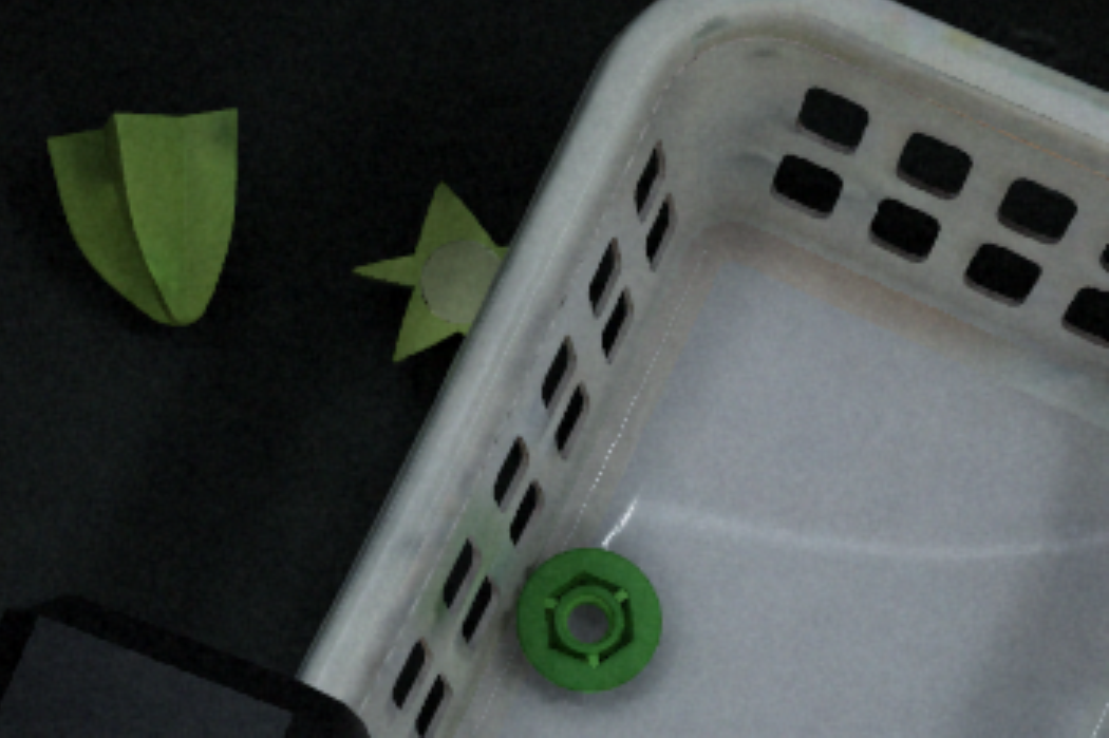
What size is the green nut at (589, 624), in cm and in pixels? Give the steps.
Real size ~ 3.4 cm
Opposite edges: (589, 547), (589, 692)
Size in the image = 692 - 547 = 145 px
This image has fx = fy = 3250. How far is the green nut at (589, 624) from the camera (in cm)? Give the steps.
Distance from the camera = focal length * real size / size in the image = 3250 * 3.4 / 145 = 76.2 cm
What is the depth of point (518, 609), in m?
0.770
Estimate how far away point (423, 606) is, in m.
0.694
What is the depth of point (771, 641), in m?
0.778
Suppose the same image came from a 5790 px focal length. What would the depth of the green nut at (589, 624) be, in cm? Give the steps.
Distance from the camera = focal length * real size / size in the image = 5790 * 3.4 / 145 = 135.8 cm
